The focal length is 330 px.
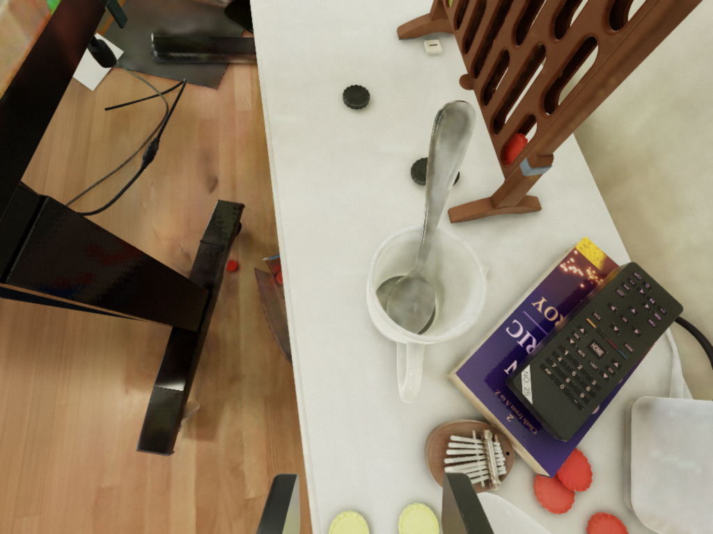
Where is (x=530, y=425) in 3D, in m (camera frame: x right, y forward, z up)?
(0.140, 0.264, -0.128)

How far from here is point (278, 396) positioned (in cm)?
85.9

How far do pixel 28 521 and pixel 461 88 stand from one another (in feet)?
4.077

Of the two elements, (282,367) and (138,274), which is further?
(282,367)

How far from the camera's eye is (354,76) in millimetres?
402

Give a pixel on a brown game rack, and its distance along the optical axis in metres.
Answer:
[483, 46], 0.329 metres

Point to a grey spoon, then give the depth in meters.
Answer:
(445,159), 0.199 meters

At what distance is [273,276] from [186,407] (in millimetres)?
377

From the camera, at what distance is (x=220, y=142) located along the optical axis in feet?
3.567

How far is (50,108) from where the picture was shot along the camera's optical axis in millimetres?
324

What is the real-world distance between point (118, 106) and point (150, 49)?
26.9cm

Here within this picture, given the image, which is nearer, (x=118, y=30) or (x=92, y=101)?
(x=92, y=101)

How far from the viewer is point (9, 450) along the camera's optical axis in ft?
2.594

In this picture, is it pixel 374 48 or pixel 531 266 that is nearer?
pixel 531 266

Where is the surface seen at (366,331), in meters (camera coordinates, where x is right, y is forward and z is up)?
(0.009, 0.308, -0.061)

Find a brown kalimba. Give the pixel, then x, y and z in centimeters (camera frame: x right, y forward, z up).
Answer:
(489, 457), at (10.5, 25.9, -15.0)

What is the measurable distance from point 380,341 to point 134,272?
16.58 inches

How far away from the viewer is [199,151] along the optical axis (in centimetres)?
107.3

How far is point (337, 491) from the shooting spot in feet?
0.877

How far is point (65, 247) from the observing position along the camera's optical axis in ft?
1.242
